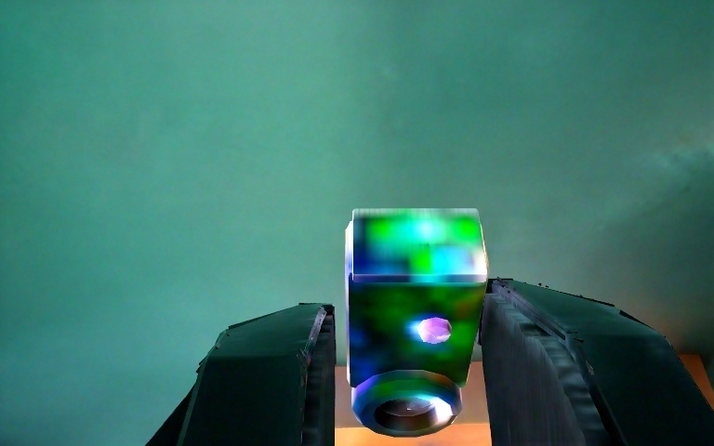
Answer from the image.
The camera is separated from the optical module seen at x=414, y=291 by 0.069 meters.
Relative to the camera, pixel x=287, y=342 sits at a depth of 0.054 meters.
Looking at pixel x=688, y=366 and pixel x=456, y=256, the one further back is pixel x=688, y=366.
The estimated depth of pixel x=405, y=309 from the camera is 0.071 meters.
Pixel x=398, y=364 and the optical module seen at x=414, y=291 sit about 0.012 meters from each other.
From pixel x=428, y=274 to pixel x=405, y=309 it is 0.007 meters.
